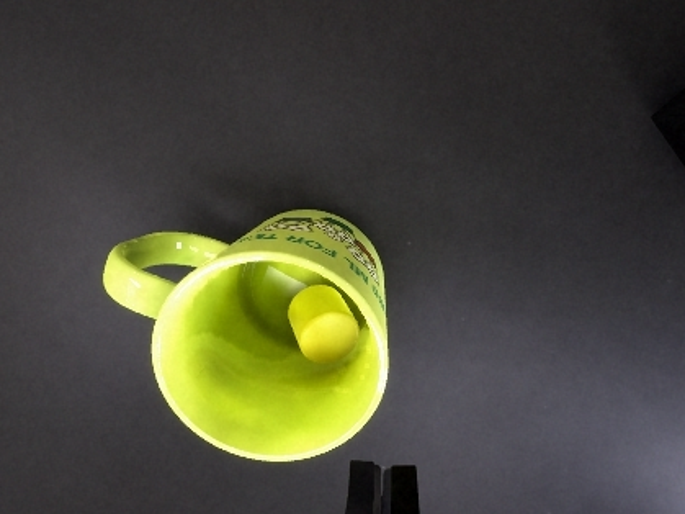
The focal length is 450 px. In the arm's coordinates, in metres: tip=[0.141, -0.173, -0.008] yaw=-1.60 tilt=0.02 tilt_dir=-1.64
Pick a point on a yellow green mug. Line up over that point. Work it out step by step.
Yellow green mug: at (277, 401)
Spot straight below the gripper: (381, 363)
Error right in the picture ≈ -0.048 m
Error up in the picture ≈ -0.036 m
Picture right, in the arm's axes = (cos(yaw), sin(yaw)) = (cos(-1.60), sin(-1.60)) = (-0.029, -1.000)
Picture up, in the arm's axes = (-sin(yaw), cos(yaw)) = (1.000, -0.029)
Move = error right × picture right + error up × picture up = -0.048 × (-0.029, -1.000) + (-0.036) × (1.000, -0.029) = (-0.035, 0.049) m
Target = tip + move = (0.141, -0.173) + (-0.035, 0.049) = (0.106, -0.124) m
Length of the move = √((-0.035)² + 0.049²) = 0.060 m
Lined up before the move (within 0.02 m)? 0.060 ≥ 0.02, so no
